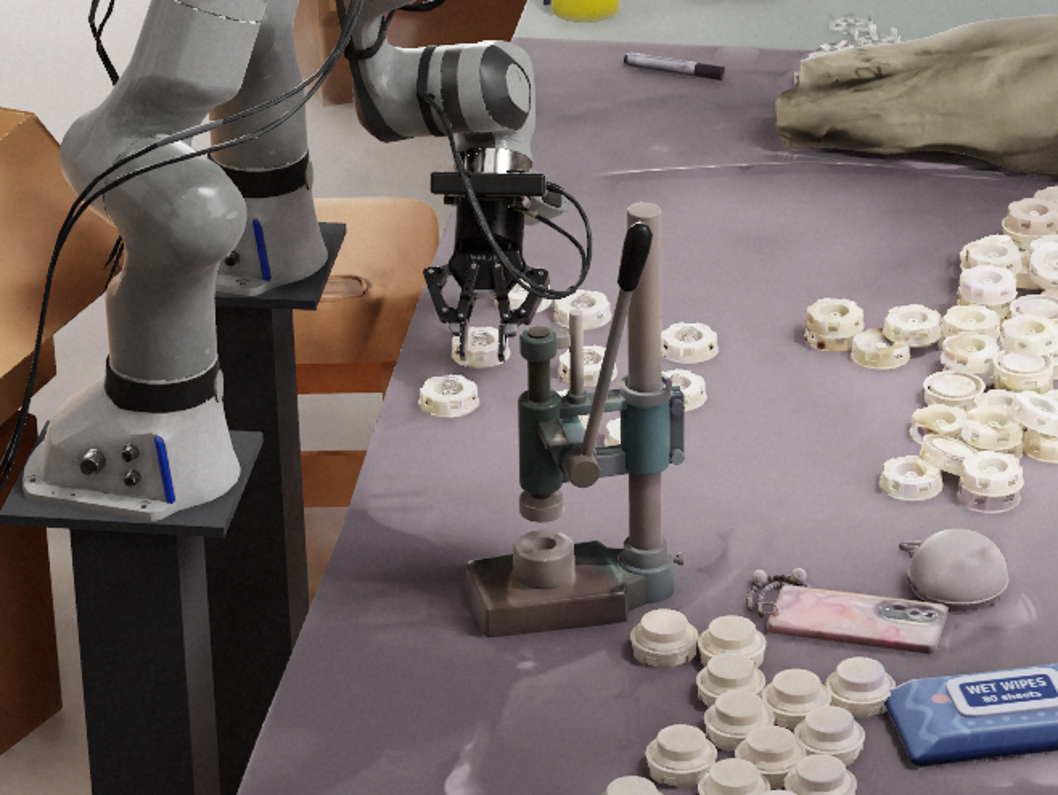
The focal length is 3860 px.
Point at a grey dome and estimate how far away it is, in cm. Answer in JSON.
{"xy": [934, 564], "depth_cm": 379.1}
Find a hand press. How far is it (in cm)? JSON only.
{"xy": [547, 424], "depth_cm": 369.8}
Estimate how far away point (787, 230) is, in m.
4.539
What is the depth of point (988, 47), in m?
4.680
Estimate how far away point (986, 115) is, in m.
4.649
